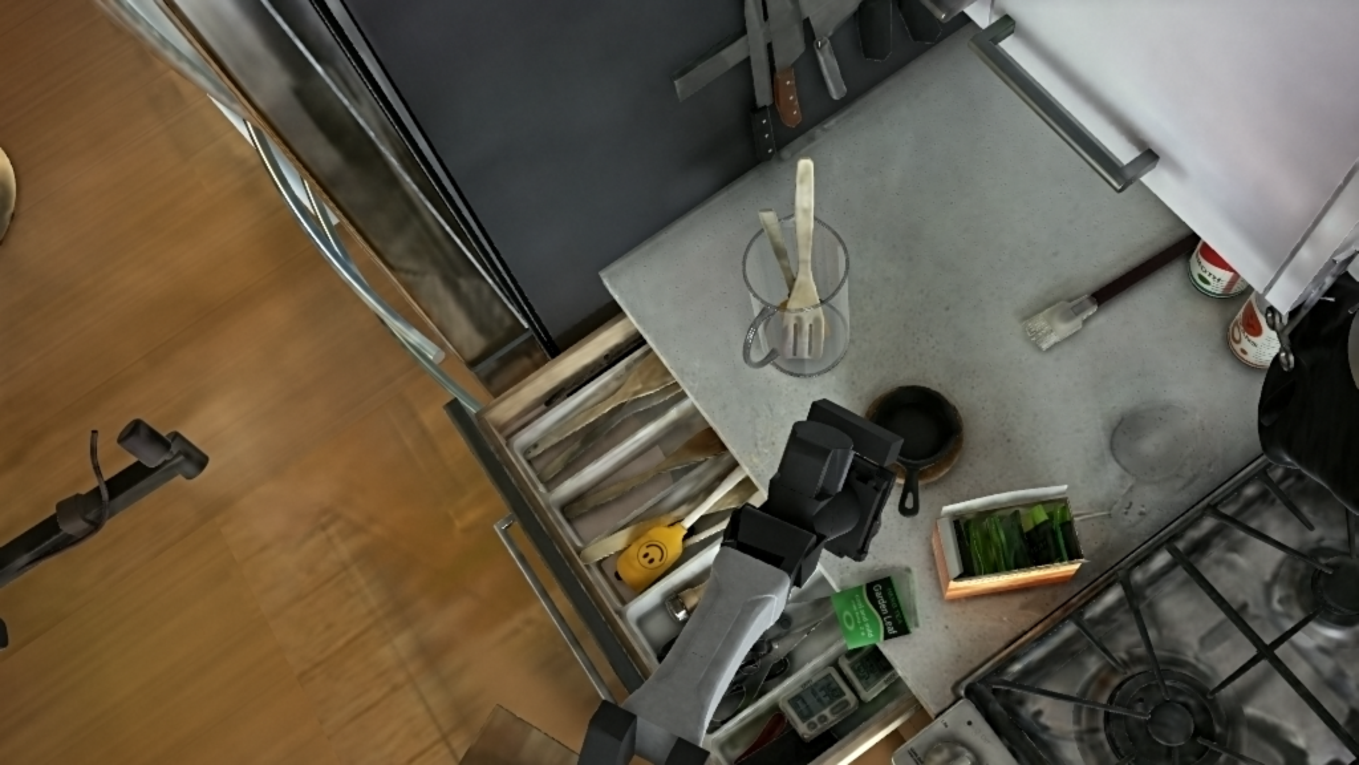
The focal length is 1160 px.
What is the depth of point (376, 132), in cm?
109.8
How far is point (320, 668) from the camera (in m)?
2.297
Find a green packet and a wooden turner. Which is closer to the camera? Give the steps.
Green packet: pixel (876, 618), depth ≈ 127.9 cm
Wooden turner: pixel (649, 383), depth ≈ 155.5 cm
Depths: 127.9 < 155.5
Closer: green packet
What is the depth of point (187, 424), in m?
2.546
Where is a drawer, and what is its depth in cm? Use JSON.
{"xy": [633, 667], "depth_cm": 135.3}
